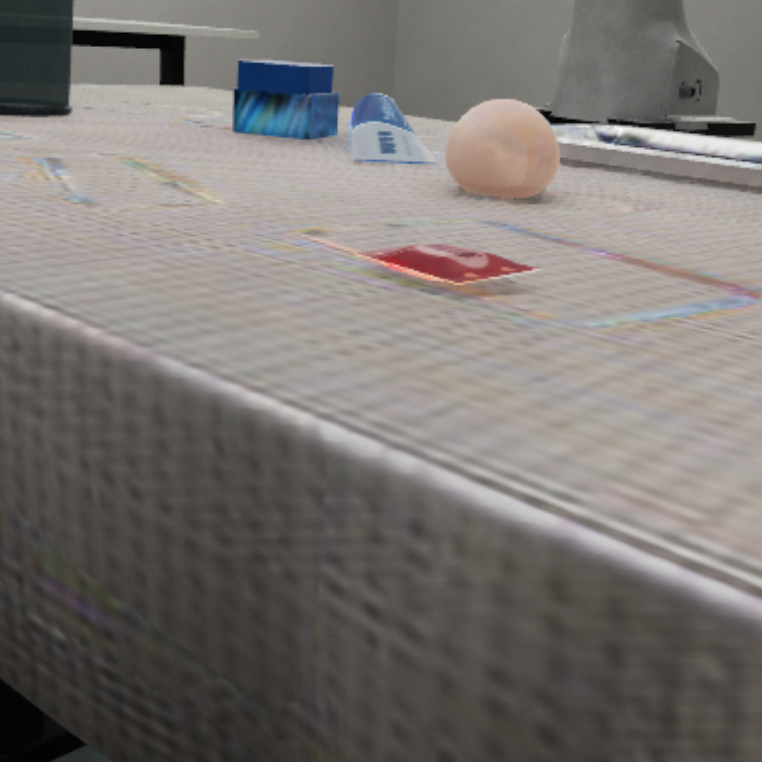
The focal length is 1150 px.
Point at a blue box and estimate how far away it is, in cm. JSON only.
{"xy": [273, 106], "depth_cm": 83.9}
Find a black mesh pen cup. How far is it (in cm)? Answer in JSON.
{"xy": [5, 81], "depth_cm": 84.8}
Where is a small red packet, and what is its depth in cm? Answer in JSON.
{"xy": [427, 259], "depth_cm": 39.1}
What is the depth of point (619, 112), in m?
1.151
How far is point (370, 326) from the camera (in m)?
0.333
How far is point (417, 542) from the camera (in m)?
0.233
